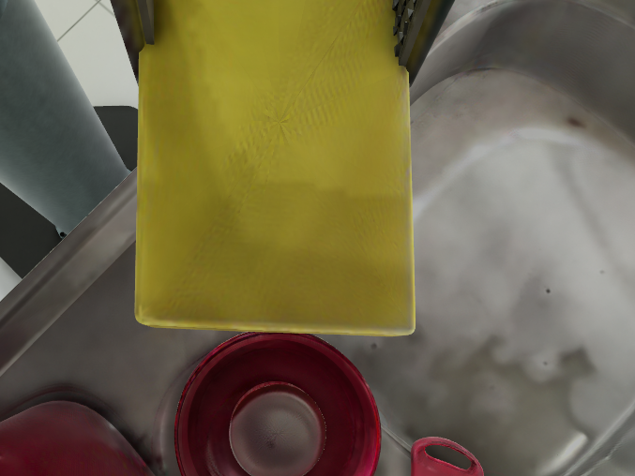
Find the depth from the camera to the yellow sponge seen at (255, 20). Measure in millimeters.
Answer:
The yellow sponge seen at (255, 20) sits about 158 millimeters away.
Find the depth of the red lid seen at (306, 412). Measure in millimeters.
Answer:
The red lid seen at (306, 412) sits about 360 millimeters away.
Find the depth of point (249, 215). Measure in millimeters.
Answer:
Point (249, 215) sits about 150 millimeters away.
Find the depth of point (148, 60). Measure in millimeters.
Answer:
Point (148, 60) sits about 149 millimeters away.
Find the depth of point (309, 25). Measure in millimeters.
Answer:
Point (309, 25) sits about 162 millimeters away.
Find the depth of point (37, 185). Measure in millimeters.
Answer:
Point (37, 185) sits about 780 millimeters away.
